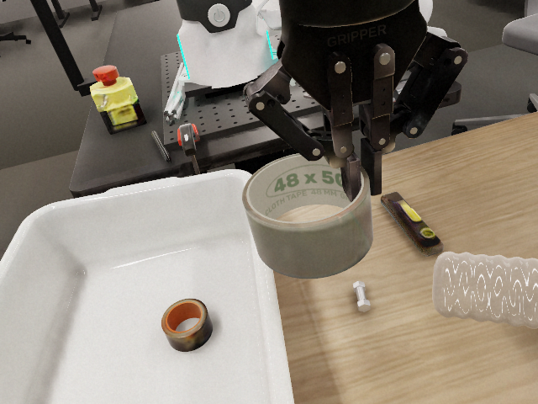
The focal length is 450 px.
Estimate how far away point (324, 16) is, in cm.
21.3
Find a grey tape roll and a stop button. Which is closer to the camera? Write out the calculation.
Grey tape roll: at (298, 181), depth ≈ 35.0 cm
Stop button: at (115, 104), depth ≈ 74.1 cm
Compare the depths: 35.0 < 74.1
Closer to the camera: grey tape roll
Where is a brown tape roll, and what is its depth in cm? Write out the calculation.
Pixel: (185, 344)
Edge pixels: (176, 302), (199, 347)
Size in the image = √((199 - 176)² + (347 - 302)²) = 51 px
Actual size ≈ 5.3 cm
Depth = focal length · actual size / size in the image = 450 · 5.3 / 51 = 46.8 cm
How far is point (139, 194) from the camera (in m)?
0.517
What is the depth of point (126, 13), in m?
1.531
